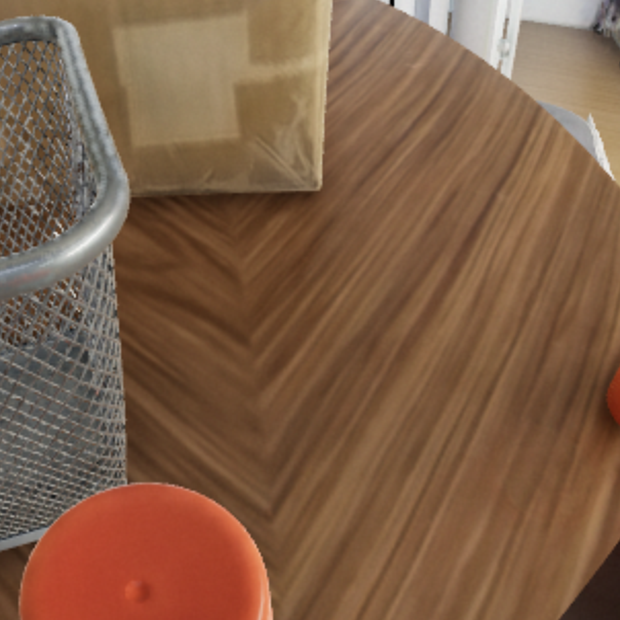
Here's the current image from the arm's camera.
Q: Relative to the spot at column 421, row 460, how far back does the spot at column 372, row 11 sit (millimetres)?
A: 224 mm
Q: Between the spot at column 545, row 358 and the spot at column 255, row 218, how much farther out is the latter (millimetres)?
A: 46 mm
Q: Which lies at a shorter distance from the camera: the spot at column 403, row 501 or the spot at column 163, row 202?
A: the spot at column 403, row 501
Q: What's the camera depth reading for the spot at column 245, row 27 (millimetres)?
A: 223 mm
